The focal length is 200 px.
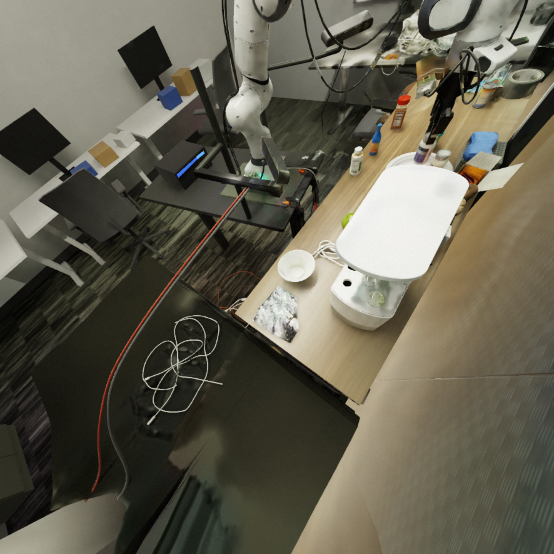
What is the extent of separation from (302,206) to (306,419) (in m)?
2.145

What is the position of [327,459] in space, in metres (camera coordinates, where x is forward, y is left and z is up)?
(0.524, -0.141, -0.507)

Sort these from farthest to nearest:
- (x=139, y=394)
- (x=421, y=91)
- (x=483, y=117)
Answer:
(x=483, y=117), (x=139, y=394), (x=421, y=91)

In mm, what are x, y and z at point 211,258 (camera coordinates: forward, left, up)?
(2225, 740, 203)

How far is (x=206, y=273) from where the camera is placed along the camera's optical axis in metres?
2.140

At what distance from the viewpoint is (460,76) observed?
53.9 centimetres

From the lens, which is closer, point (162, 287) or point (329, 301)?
point (329, 301)

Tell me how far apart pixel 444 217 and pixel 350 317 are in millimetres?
285

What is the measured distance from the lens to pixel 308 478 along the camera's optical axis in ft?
1.679

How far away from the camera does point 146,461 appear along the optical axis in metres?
0.594

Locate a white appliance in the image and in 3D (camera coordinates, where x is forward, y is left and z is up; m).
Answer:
(411,226), at (0.352, -0.225, 0.085)

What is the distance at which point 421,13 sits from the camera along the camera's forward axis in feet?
1.629

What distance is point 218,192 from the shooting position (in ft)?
4.146

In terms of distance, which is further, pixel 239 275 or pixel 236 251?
pixel 236 251

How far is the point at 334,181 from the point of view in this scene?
2.421 m

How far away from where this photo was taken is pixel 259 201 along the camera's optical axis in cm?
113.5

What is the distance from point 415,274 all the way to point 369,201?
170 mm

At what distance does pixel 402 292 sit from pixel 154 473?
905mm

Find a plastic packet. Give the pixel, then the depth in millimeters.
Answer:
[274,314], 634 millimeters
